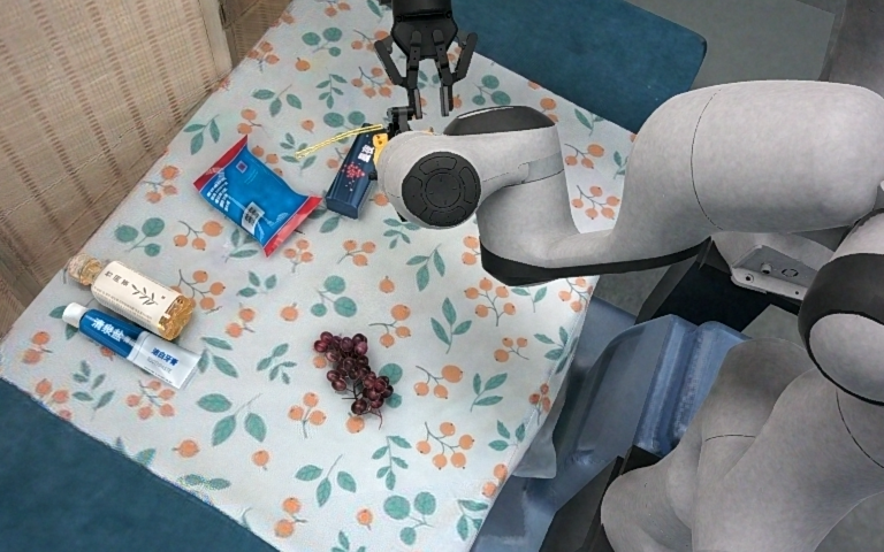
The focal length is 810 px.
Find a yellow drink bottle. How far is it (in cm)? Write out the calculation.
Location: (119, 290)
Edge pixels: (84, 267), (186, 323)
Span in the image = sqrt((186 - 84)^2 + (323 - 267)^2) = 116 px
Actual span: about 16.5 cm
Depth = focal length * actual span / span in the image = 810 * 16.5 / 116 = 115.2 cm
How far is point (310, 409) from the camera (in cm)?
114.4
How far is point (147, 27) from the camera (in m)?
1.218
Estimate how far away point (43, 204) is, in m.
1.375
